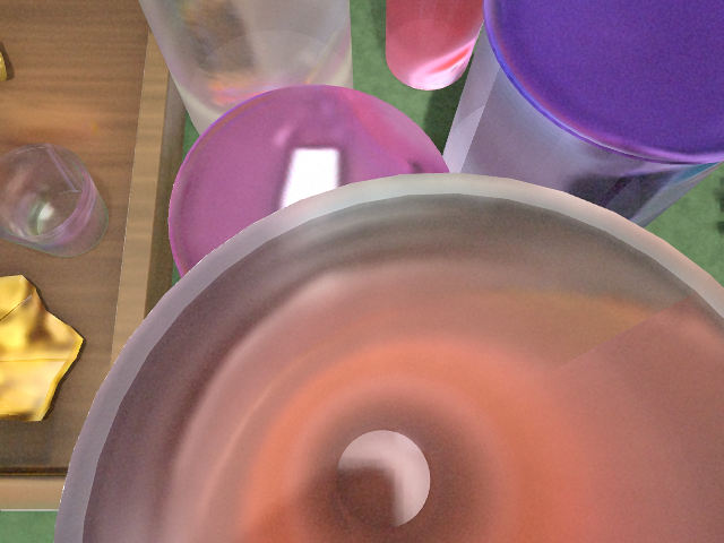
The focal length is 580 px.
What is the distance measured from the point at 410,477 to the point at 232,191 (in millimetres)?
162

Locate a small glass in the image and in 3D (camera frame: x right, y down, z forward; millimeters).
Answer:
(32, 177), at (-204, -59, 360)

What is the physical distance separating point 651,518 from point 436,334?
0.162 ft

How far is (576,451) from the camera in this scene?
0.114 meters

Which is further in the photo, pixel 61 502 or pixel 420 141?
pixel 420 141

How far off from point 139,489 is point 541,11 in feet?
0.829

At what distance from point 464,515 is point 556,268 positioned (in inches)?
4.53

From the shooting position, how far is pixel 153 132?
36.5 cm

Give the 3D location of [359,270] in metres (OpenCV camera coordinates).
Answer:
(0.000, 0.000, 0.091)

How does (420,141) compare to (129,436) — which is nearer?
(129,436)

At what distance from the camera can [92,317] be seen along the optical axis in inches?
14.28

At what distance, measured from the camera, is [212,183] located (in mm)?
293

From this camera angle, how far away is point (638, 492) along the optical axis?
97mm

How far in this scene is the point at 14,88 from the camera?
1.352 ft

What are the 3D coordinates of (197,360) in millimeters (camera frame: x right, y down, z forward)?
(-22, 12, 79)

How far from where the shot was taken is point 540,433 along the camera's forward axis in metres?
0.126

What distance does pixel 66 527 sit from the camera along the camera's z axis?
0.063m
